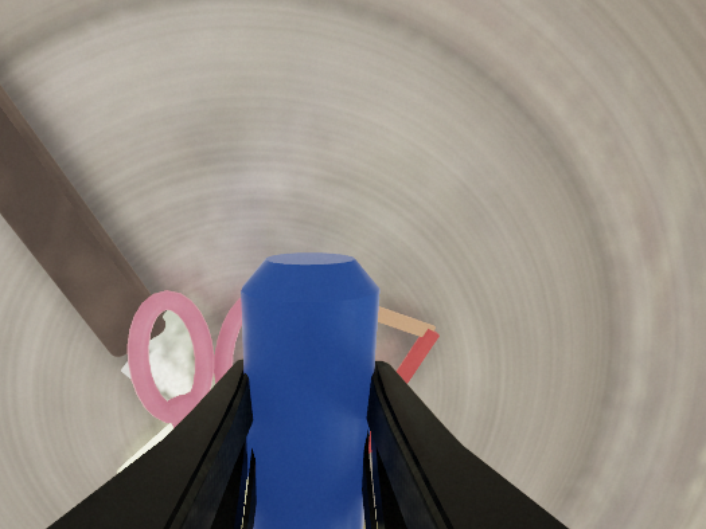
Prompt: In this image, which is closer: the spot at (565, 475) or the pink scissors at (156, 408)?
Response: The pink scissors at (156, 408).

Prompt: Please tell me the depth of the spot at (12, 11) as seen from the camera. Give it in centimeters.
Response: Roughly 13.5 centimeters.

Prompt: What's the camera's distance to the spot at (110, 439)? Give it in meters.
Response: Roughly 0.184 meters.

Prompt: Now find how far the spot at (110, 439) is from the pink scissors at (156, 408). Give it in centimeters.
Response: Roughly 4.5 centimeters.

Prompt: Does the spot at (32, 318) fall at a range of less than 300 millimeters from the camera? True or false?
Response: True.

